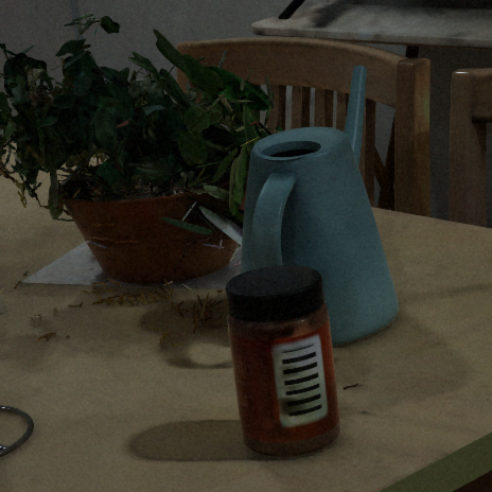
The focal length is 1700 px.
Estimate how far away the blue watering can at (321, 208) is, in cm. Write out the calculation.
Physical size ≈ 11.1 cm
Opposite edges: (244, 219), (369, 202)
Apparent size = √((369 − 244)² + (219 − 202)²) = 126 px
Distance from the camera = focal length × physical size ÷ apparent size = 1700 × 11.1 ÷ 126 = 149.8 cm
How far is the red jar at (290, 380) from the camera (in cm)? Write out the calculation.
Physical size ≈ 7.4 cm
Opposite edges: (235, 387), (335, 376)
Apparent size = √((335 − 235)² + (387 − 376)²) = 101 px
Distance from the camera = focal length × physical size ÷ apparent size = 1700 × 7.4 ÷ 101 = 124.6 cm
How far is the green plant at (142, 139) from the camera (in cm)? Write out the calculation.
Physical size ≈ 22.7 cm
Opposite edges: (142, 56), (142, 283)
Apparent size = 283 − 56 = 227 px
Distance from the camera = focal length × physical size ÷ apparent size = 1700 × 22.7 ÷ 227 = 170.0 cm
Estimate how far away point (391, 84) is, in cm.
212.2
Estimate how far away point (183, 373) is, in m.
1.451
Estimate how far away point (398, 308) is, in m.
1.521
